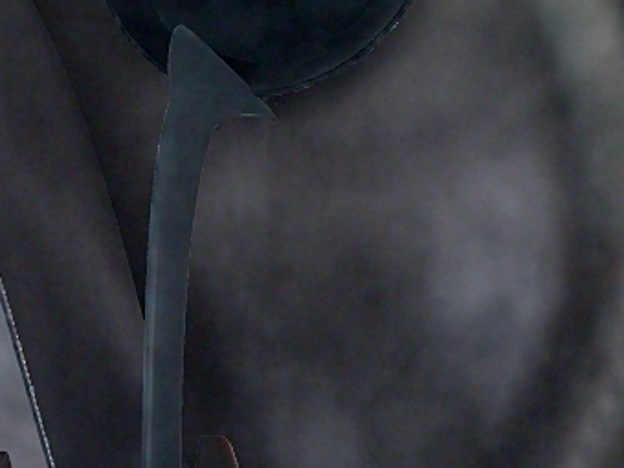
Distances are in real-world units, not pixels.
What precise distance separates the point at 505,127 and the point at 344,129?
3.5 cm

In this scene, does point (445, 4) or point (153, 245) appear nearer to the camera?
point (153, 245)

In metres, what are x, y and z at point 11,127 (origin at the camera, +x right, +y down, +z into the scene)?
(-0.056, -0.020, 0.161)

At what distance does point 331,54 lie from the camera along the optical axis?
17.7cm

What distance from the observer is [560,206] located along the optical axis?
197 millimetres

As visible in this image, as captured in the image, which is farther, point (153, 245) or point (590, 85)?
point (590, 85)

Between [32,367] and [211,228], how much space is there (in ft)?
0.227

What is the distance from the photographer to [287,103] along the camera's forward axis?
199 millimetres

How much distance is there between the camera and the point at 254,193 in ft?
0.664

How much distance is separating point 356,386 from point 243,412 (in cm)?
2.8

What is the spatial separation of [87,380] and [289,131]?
7.2cm

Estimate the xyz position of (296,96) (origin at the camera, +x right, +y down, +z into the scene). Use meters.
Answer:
(-0.004, -0.031, 0.199)

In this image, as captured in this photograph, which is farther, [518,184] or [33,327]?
[518,184]

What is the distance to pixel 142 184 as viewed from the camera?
0.670ft

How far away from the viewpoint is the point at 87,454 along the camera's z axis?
0.516 feet

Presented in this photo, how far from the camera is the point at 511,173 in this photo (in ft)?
0.647

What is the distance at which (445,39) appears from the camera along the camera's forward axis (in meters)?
0.195
